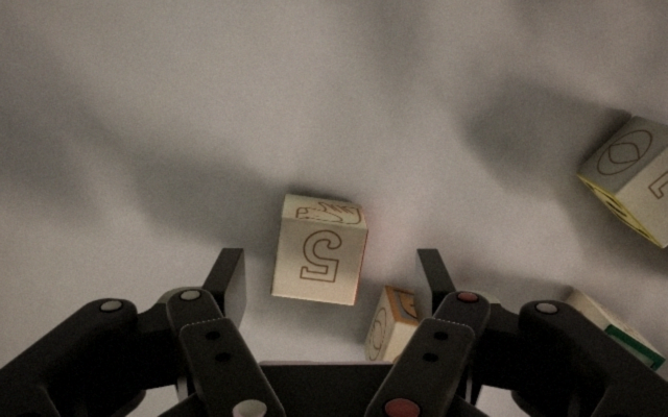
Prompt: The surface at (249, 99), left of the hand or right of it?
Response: left

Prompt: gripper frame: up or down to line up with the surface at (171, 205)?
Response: up

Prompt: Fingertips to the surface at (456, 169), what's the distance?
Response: 6.5 centimetres

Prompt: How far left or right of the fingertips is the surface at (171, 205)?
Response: left by 6.2 centimetres

